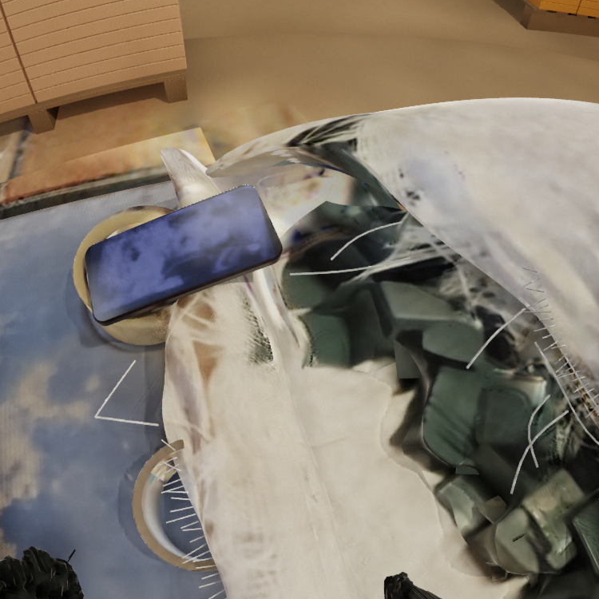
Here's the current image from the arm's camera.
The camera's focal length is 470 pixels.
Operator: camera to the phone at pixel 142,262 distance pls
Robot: About 343 mm.
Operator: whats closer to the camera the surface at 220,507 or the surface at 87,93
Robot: The surface at 220,507.
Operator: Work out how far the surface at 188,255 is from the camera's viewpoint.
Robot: About 338 mm.
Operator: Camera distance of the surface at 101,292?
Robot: About 337 mm.
